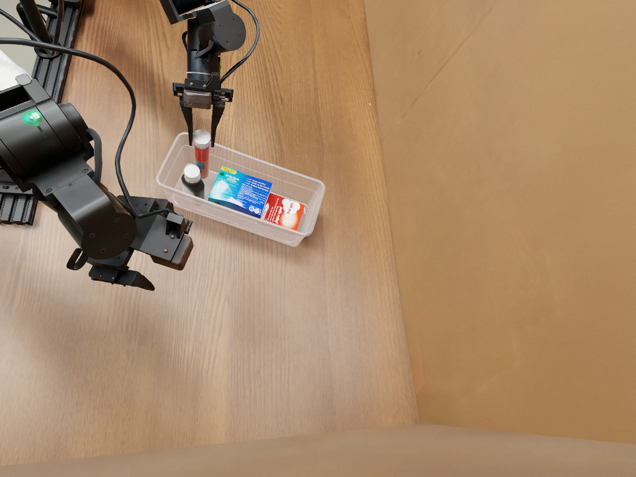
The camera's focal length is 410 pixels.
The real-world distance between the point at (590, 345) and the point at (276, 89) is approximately 0.864 meters.
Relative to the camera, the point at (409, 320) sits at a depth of 0.869 meters.
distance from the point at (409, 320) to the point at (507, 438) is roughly 0.345 meters
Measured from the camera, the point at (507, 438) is 0.541 meters away.
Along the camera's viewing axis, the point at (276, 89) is 1.041 meters out.
